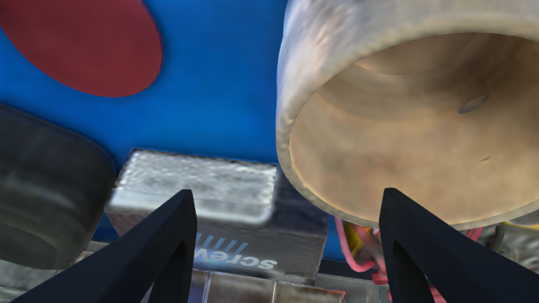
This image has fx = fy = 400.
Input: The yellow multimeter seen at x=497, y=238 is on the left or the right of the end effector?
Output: Right
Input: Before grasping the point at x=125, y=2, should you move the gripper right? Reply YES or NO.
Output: NO
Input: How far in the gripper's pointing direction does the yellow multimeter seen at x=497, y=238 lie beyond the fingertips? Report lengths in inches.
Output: About 2.7 inches
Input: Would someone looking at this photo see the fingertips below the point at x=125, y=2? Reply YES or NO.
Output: YES
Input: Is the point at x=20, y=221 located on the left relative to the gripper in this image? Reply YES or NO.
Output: YES
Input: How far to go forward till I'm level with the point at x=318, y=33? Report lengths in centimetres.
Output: About 2.2 centimetres
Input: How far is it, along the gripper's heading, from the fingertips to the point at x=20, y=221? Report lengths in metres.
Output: About 0.077 metres
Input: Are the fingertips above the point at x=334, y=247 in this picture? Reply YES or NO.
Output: YES
